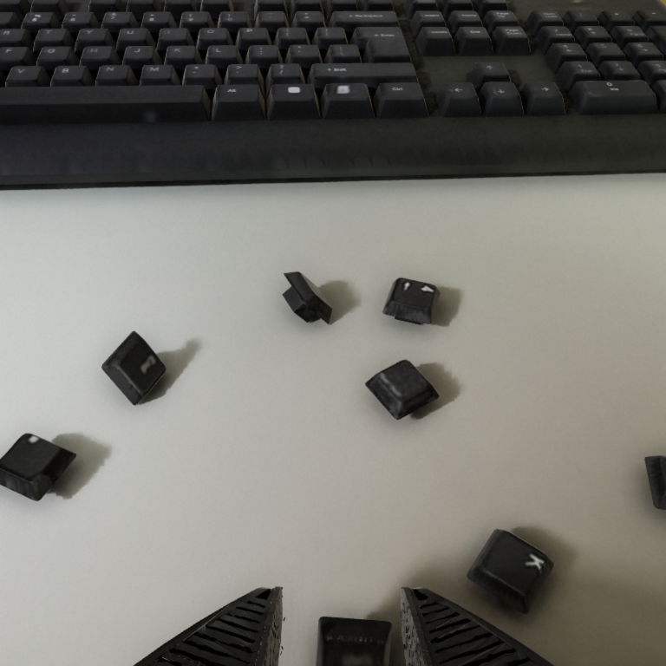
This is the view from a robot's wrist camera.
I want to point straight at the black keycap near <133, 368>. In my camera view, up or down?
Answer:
Up, in the camera frame.
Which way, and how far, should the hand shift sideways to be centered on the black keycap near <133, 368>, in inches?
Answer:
Probably 2.6 in to the left.
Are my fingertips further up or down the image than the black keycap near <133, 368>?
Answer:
In the image, the fingertips appear further down.
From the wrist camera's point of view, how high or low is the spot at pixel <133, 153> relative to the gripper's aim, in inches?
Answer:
I'd say 3.5 in up.
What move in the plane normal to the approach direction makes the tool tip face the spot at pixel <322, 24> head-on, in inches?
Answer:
The move is 0.3 in to the left and 5.7 in up.
